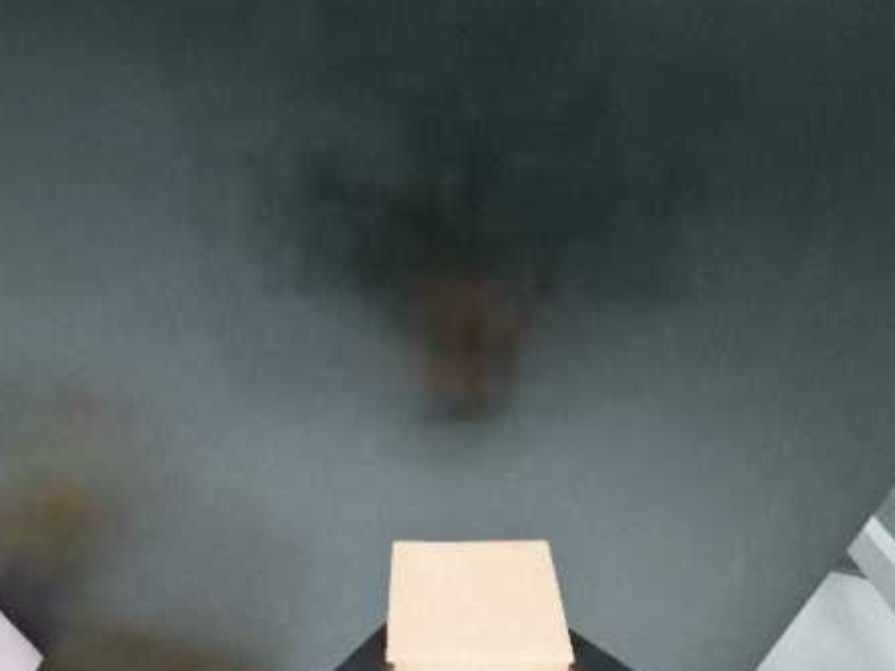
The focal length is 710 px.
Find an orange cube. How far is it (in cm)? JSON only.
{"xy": [494, 607], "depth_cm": 14.3}
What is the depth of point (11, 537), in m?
0.221
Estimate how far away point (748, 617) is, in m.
0.235
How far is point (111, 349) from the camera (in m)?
0.187
